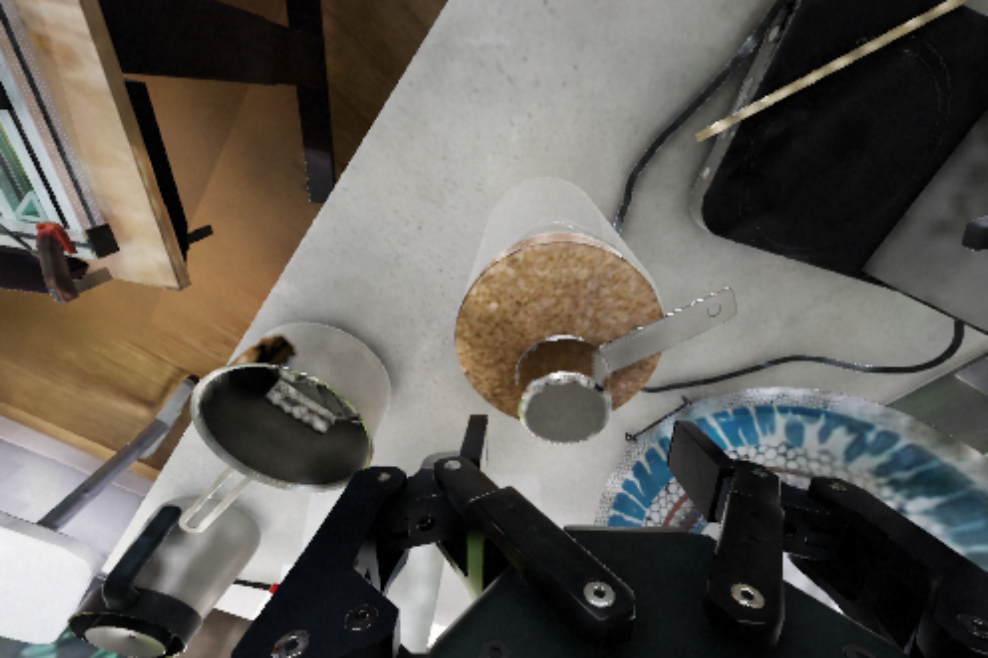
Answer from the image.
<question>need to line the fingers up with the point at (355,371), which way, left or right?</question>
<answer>Left</answer>
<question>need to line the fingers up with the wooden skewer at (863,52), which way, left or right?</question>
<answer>Right</answer>
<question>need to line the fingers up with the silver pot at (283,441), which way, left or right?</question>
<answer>Left</answer>
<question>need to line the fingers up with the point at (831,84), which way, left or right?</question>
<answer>Right</answer>
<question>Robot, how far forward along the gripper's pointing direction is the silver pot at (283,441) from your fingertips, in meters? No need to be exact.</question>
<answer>0.28 m</answer>
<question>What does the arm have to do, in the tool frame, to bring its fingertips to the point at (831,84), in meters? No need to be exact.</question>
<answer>Right by 0.20 m; up by 0.18 m; forward by 0.18 m</answer>
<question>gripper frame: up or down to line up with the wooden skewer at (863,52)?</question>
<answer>Up</answer>
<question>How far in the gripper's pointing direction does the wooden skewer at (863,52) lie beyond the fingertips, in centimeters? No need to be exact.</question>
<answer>17 cm</answer>
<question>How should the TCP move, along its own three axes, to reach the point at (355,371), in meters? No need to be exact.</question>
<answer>Left by 0.19 m; down by 0.05 m; forward by 0.24 m</answer>
